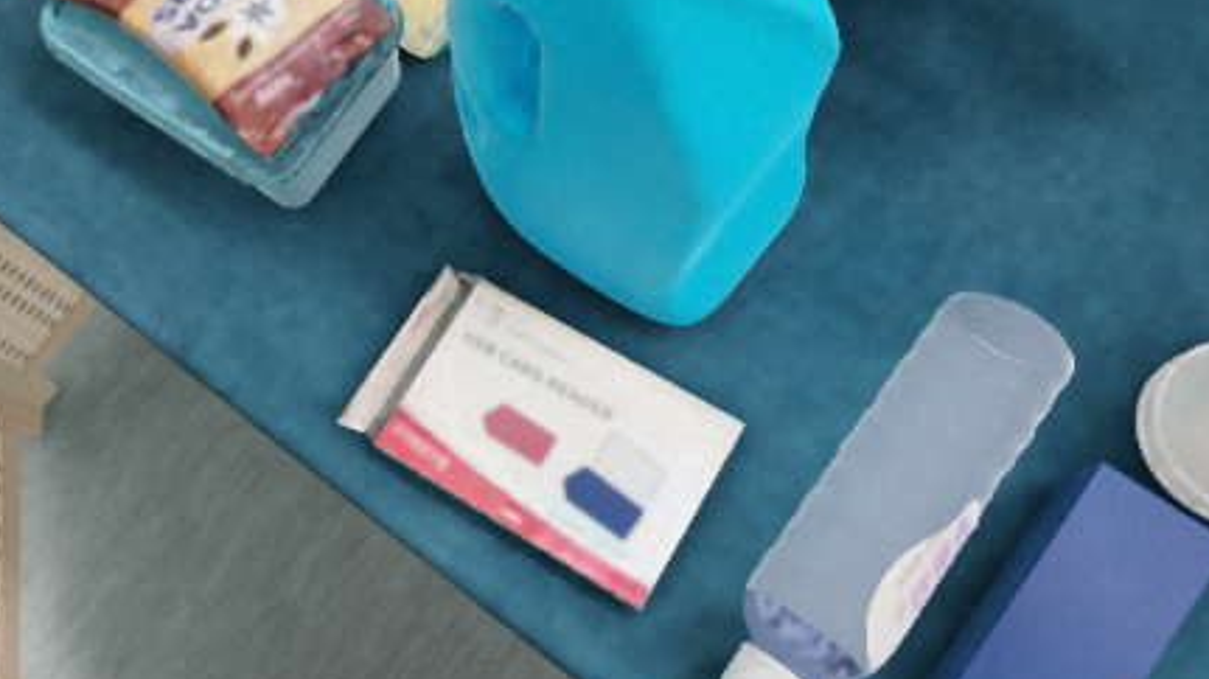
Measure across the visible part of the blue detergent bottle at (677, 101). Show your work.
True size ≈ 13.1 cm
Opposite edges: (446, 38), (804, 136)
Apparent size = √((804 − 446)² + (136 − 38)²) = 371 px
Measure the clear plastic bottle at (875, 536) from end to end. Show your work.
True size ≈ 16.5 cm
Opposite edges: (785, 667), (1031, 311)
Apparent size = √((1031 − 785)² + (667 − 311)²) = 433 px
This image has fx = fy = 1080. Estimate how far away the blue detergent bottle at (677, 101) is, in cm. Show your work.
Depth = focal length × true size ÷ apparent size = 1080 × 13.1 ÷ 371 = 38.1 cm
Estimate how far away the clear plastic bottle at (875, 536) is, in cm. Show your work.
Depth = focal length × true size ÷ apparent size = 1080 × 16.5 ÷ 433 = 41.2 cm
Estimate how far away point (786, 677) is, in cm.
39.4
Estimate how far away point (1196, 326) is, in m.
0.46
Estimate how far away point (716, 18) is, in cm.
30.1
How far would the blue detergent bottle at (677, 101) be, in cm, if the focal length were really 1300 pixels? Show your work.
Depth = focal length × true size ÷ apparent size = 1300 × 13.1 ÷ 371 = 45.9 cm
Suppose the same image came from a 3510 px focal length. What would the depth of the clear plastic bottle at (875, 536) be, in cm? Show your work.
Depth = focal length × true size ÷ apparent size = 3510 × 16.5 ÷ 433 = 133.8 cm
